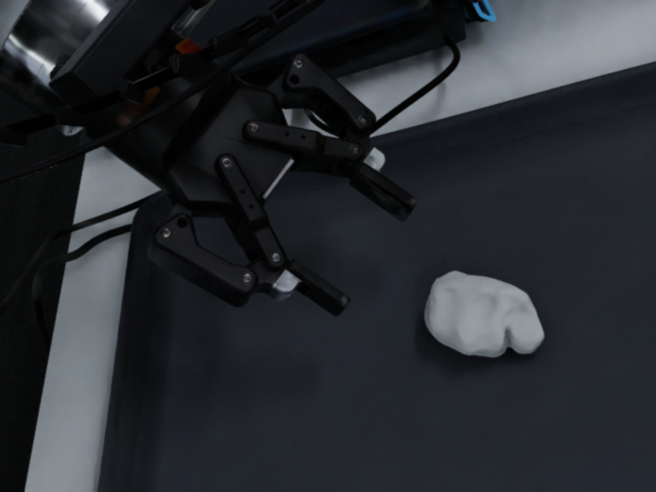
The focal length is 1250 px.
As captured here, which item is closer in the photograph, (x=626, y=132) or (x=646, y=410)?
(x=646, y=410)

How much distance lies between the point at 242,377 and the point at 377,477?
0.375 ft

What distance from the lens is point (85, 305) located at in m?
0.81

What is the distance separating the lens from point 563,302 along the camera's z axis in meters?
0.68

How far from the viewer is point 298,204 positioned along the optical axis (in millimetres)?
797

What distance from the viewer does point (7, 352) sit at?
1.93 meters

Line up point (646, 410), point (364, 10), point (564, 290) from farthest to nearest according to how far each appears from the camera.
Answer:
point (364, 10)
point (564, 290)
point (646, 410)

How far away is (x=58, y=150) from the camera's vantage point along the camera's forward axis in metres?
2.20

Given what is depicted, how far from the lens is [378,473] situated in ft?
2.14

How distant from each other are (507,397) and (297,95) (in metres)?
0.20

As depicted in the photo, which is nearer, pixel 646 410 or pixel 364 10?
pixel 646 410

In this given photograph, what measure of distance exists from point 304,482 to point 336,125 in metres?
0.20

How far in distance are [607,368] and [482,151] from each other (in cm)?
18.2

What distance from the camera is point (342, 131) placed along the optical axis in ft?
2.33

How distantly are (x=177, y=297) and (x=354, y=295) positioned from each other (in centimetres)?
12.1

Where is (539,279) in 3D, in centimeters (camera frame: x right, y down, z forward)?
(11.7, 1.9, 69.3)

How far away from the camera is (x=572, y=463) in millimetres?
617

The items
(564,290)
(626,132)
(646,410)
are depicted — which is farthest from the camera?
(626,132)

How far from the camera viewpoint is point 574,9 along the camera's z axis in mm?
823

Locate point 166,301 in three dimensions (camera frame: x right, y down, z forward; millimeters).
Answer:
(-102, 35, 785)

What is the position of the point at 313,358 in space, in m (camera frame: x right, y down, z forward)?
(-0.009, 0.064, 0.715)

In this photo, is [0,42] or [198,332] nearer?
[0,42]

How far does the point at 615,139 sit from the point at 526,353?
156mm
